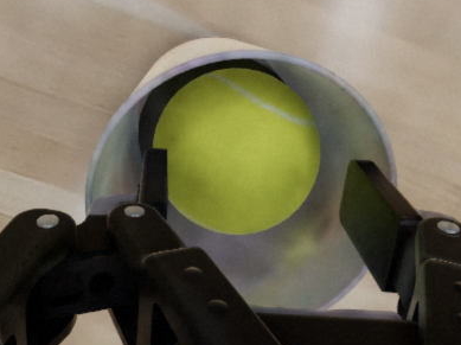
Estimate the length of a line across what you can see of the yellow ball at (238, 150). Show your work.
True size ~ 6.0 cm
Opposite edges: (215, 71), (262, 231)
Size in the image = sqrt((262 - 215)**2 + (231 - 71)**2) = 167 px
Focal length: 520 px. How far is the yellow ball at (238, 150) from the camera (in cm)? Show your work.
Distance from the camera = focal length * true size / size in the image = 520 * 6.0 / 167 = 18.7 cm
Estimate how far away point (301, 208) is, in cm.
22.5
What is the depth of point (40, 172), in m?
0.29
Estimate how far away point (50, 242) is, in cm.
10.5
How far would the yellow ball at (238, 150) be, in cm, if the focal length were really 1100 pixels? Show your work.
Distance from the camera = focal length * true size / size in the image = 1100 * 6.0 / 167 = 39.5 cm
